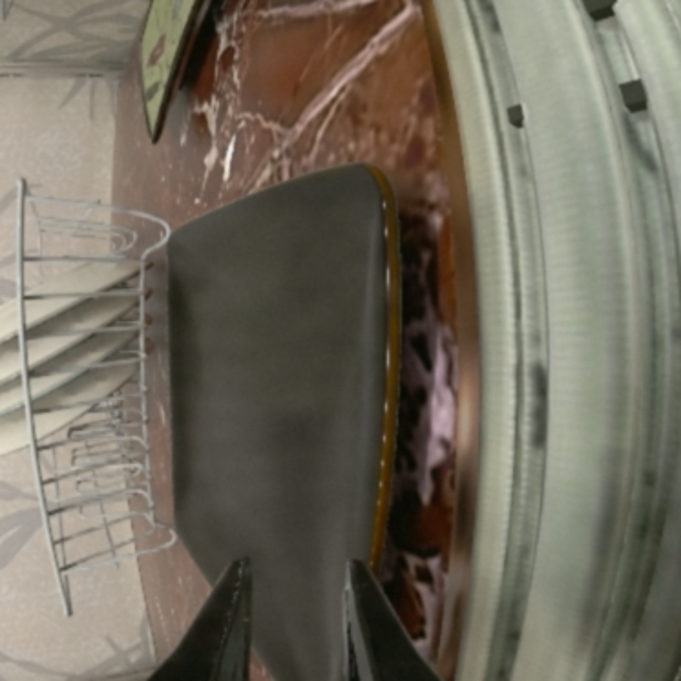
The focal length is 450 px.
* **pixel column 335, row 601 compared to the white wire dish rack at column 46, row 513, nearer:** pixel column 335, row 601
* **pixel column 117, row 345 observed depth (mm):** 314
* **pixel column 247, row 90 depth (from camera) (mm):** 212
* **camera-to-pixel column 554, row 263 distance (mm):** 88
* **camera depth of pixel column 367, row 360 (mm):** 113
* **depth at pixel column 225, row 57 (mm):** 239
